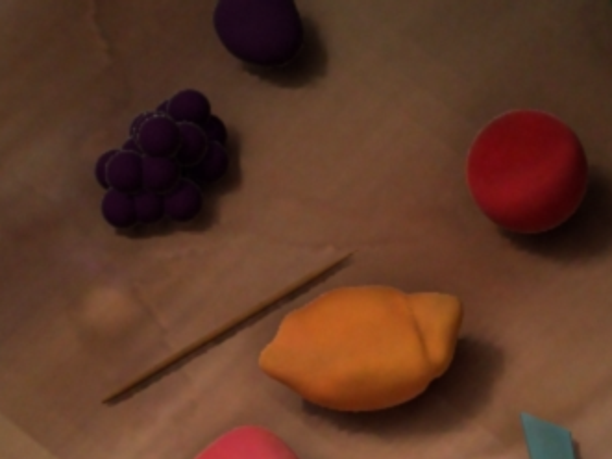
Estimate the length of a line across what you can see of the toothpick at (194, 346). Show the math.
Physical size ≈ 7.4 cm
Endpoints: (101, 402), (358, 249)
Size in the image = √((358 − 101)² + (402 − 249)²) = 299 px
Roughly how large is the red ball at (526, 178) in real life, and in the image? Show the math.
Physical size ≈ 3.0 cm
Endpoints: (526, 109), (526, 232)
Size in the image = 232 − 109 = 123 px
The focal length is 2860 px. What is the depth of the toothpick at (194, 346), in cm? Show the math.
Distance = focal length × physical size ÷ size in the image = 2860 × 7.4 ÷ 299 = 70.8 cm
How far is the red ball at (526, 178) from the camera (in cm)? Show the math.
Distance = focal length × physical size ÷ size in the image = 2860 × 3.0 ÷ 123 = 69.8 cm
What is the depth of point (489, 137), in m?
0.686
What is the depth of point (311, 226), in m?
0.704
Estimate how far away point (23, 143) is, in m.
0.713
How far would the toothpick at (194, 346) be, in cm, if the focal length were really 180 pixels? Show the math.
Distance = focal length × physical size ÷ size in the image = 180 × 7.4 ÷ 299 = 4.5 cm
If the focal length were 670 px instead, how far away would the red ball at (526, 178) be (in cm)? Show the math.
Distance = focal length × physical size ÷ size in the image = 670 × 3.0 ÷ 123 = 16.3 cm
